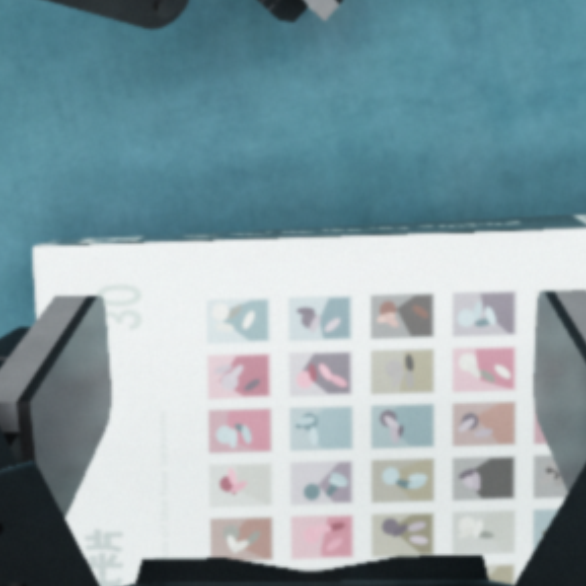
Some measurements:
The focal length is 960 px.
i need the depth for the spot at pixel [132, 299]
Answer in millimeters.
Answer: 229 mm
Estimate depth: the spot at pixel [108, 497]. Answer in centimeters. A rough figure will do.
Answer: 24 cm
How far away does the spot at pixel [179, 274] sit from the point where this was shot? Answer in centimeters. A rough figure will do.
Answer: 23 cm
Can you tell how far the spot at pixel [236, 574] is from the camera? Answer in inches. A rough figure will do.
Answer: 4 in
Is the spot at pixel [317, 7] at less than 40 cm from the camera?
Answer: Yep
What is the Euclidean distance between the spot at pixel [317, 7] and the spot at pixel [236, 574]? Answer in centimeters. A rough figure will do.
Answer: 15 cm
